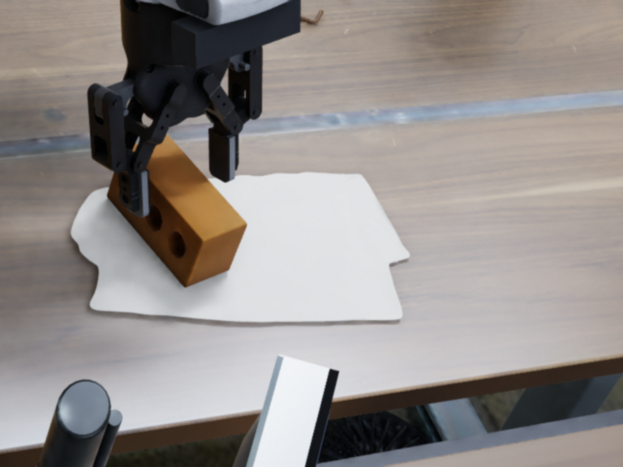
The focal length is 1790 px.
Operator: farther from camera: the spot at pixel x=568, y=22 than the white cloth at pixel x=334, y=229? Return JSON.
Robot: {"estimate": true}
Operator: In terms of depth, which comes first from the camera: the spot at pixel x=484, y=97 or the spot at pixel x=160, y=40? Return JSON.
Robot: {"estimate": "spot at pixel x=160, y=40"}
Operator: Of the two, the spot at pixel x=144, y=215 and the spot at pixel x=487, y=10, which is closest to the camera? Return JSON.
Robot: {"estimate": "spot at pixel x=144, y=215"}
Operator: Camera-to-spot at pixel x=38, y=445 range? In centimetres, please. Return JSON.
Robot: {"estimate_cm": 117}
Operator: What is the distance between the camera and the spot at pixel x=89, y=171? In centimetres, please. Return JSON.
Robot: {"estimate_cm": 135}
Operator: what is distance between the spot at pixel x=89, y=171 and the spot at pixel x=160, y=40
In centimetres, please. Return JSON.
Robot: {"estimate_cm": 19}
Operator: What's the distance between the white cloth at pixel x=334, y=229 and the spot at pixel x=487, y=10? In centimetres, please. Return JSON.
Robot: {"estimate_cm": 36}
